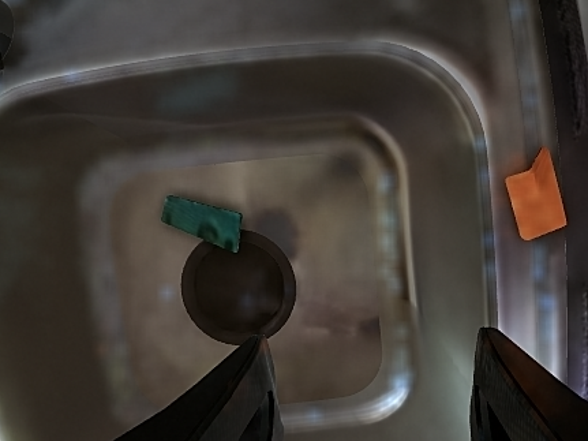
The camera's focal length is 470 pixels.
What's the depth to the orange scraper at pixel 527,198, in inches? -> 8.9 inches or so.
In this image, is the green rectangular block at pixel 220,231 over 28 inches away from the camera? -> No.
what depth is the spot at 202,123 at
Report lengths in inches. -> That's 14.2 inches.
